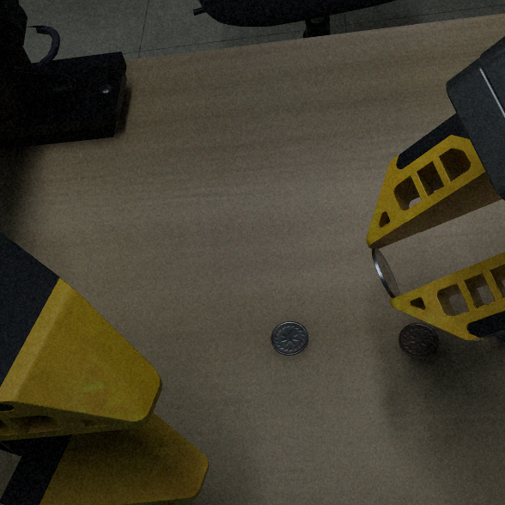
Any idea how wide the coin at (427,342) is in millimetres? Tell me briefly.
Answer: I'd put it at 24 millimetres.
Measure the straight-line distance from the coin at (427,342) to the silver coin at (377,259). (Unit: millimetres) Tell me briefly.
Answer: Close to 151 millimetres.
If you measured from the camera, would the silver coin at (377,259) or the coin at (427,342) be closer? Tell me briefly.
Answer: The silver coin is the nearer one.
